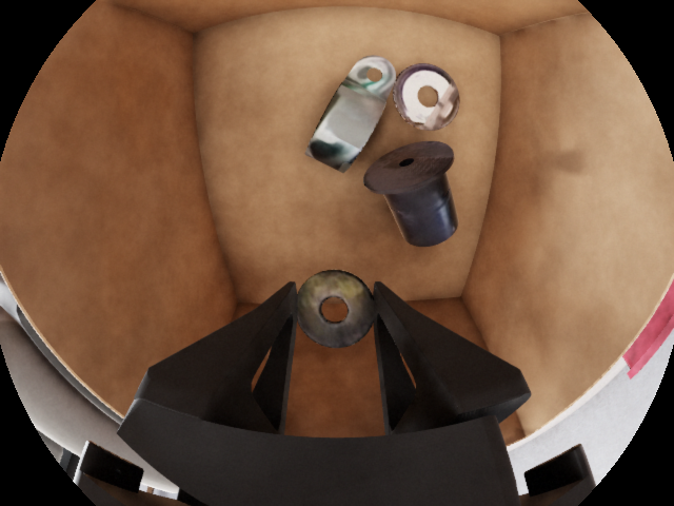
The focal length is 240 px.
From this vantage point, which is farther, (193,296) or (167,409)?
(193,296)

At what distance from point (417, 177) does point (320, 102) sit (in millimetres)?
68

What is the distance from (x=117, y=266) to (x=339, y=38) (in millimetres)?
150

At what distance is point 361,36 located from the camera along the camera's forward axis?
9.2cm

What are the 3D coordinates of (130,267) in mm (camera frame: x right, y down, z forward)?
(-84, 6, 72)

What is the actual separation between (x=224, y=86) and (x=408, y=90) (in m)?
0.103

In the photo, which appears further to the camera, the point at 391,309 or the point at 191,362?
the point at 391,309

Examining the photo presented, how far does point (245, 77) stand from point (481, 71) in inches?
5.47

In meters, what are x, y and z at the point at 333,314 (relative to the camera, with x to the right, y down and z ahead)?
(-0.003, 0.046, 0.176)

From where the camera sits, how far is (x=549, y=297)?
85 mm

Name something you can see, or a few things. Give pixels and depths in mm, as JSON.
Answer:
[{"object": "wide metal washer", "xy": [329, 335], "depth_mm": 109}, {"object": "metal strap clamp", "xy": [359, 93], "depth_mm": 102}, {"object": "thick bright washer", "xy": [427, 121], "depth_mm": 115}, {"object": "dark flanged cylinder", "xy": [393, 174], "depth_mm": 106}]

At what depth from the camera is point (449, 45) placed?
0.091 meters

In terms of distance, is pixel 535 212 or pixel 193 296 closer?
pixel 535 212

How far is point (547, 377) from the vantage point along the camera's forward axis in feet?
0.251

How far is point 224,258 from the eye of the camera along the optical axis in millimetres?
165

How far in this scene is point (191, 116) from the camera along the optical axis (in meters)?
0.107

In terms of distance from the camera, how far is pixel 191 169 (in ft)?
0.382

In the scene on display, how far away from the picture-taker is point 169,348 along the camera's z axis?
9.2 cm
